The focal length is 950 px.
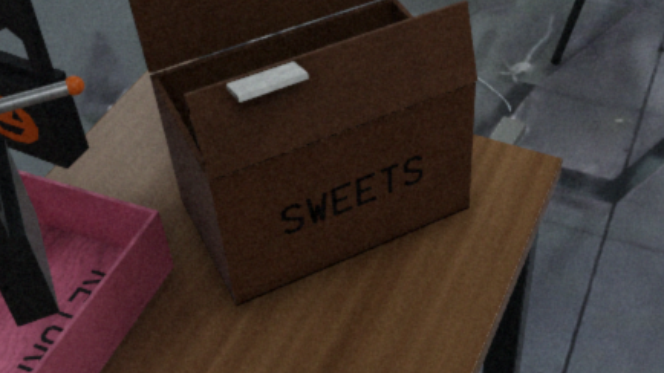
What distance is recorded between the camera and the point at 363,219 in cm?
62.2

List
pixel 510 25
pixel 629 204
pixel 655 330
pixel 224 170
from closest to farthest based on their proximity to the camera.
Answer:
pixel 224 170
pixel 655 330
pixel 629 204
pixel 510 25

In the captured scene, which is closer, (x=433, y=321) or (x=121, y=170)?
(x=433, y=321)

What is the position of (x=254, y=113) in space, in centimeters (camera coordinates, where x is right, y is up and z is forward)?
(-4.3, 4.0, 53.0)

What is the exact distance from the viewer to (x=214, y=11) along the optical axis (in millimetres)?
600

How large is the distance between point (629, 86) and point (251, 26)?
1659 millimetres

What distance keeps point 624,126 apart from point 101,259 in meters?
1.58

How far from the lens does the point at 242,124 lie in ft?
1.74

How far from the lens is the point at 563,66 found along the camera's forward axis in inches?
85.28

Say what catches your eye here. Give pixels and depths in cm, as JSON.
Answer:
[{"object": "carton", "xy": [383, 130], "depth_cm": 57.5}]

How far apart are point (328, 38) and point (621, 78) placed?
1626 millimetres

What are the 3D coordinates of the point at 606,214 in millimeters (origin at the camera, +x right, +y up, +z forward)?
(542, -57, 1842)

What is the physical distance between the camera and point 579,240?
5.909 feet

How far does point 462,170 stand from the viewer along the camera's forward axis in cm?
63.6

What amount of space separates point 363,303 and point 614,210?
134.5 cm

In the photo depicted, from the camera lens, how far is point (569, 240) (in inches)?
70.98

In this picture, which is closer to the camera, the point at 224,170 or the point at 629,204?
the point at 224,170

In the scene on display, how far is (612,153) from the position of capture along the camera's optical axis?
1958 mm
